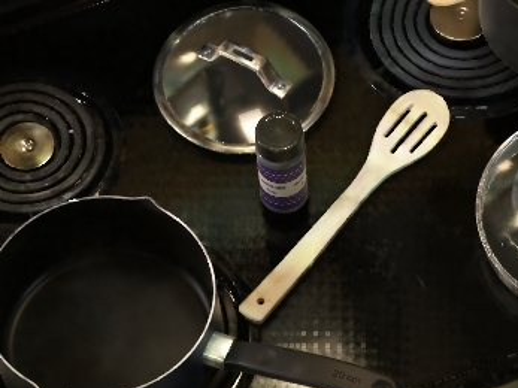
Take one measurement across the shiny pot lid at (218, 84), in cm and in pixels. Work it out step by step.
Real size ≈ 17.7 cm
Endpoints: (159, 110), (325, 40)
Size in the image = √((325 − 159)² + (110 − 40)²) = 180 px
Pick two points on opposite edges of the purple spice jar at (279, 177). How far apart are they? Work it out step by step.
Real size ≈ 4.3 cm
Endpoints: (260, 180), (305, 175)
Size in the image = √((305 − 260)² + (180 − 175)²) = 45 px
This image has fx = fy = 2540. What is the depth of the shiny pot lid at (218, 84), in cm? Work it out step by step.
Depth = focal length × real size ÷ size in the image = 2540 × 17.7 ÷ 180 = 249.8 cm
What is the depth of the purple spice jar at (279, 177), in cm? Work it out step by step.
Depth = focal length × real size ÷ size in the image = 2540 × 4.3 ÷ 45 = 242.7 cm
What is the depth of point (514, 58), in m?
2.44
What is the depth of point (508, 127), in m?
2.45
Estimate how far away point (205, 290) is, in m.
2.33
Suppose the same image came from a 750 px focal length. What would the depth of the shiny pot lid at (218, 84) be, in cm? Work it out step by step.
Depth = focal length × real size ÷ size in the image = 750 × 17.7 ÷ 180 = 73.8 cm
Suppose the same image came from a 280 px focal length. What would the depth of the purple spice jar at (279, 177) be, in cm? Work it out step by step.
Depth = focal length × real size ÷ size in the image = 280 × 4.3 ÷ 45 = 26.8 cm
